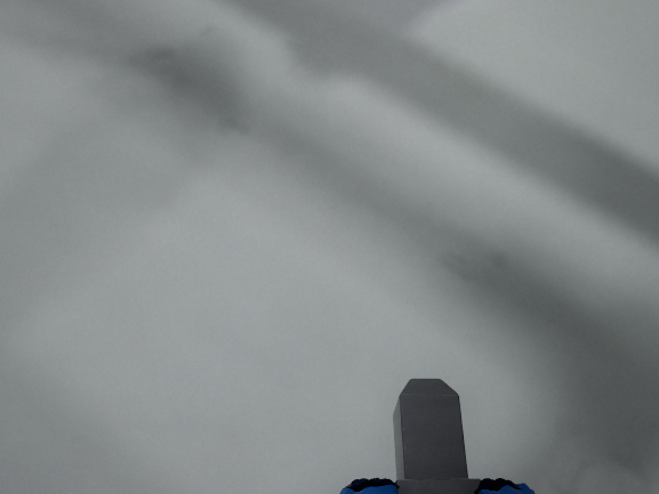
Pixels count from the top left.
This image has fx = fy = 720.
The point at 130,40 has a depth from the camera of twenty-two centimetres.
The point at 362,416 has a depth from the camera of sixteen centimetres.
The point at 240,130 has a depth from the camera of twenty centimetres.
